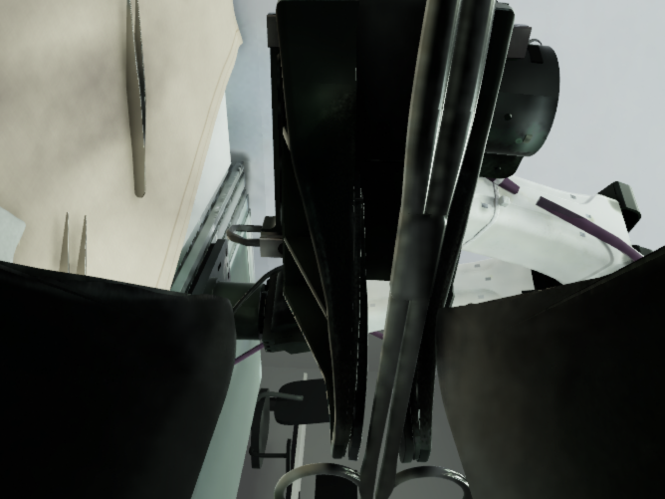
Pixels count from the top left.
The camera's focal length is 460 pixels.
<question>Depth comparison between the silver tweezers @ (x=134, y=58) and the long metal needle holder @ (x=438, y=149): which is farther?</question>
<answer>the silver tweezers</answer>
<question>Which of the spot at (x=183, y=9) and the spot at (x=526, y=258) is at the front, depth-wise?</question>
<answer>the spot at (x=526, y=258)</answer>
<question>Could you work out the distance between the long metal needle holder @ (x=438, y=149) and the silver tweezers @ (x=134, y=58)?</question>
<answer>about 0.299 m</answer>
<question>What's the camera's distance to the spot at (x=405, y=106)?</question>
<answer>about 0.148 m</answer>
